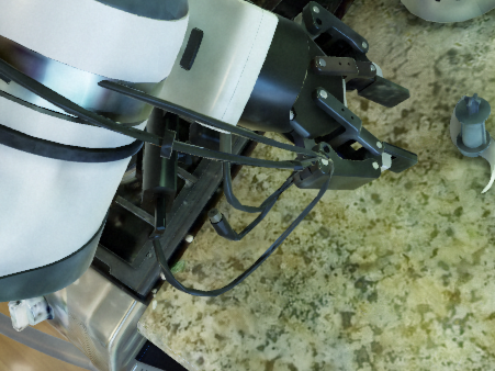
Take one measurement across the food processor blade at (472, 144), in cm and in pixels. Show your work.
True size ~ 3.1 cm
Opposite edges: (457, 147), (493, 140)
Apparent size = sqrt((493 - 457)**2 + (147 - 140)**2) = 37 px
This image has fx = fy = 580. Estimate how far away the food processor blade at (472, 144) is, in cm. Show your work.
Depth = focal length * true size / apparent size = 580 * 3.1 / 37 = 48.6 cm
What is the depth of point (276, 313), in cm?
53.2
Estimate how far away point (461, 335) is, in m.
0.47
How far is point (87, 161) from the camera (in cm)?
23.0
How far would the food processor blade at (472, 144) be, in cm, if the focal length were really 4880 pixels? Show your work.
Depth = focal length * true size / apparent size = 4880 * 3.1 / 37 = 408.9 cm
